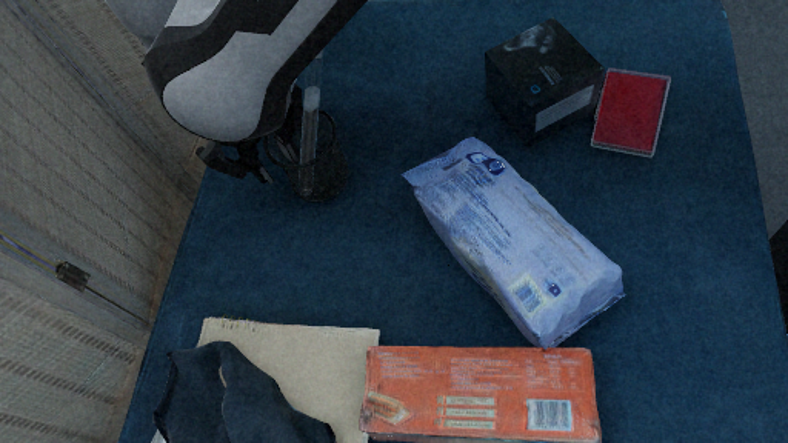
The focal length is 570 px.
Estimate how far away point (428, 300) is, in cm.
67.2
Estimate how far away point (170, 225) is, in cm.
110.5
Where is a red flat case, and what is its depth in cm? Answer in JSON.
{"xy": [630, 133], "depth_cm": 71.8}
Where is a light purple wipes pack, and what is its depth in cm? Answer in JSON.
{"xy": [579, 279], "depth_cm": 54.8}
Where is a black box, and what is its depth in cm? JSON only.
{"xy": [562, 88], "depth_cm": 67.5}
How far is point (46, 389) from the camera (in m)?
0.709
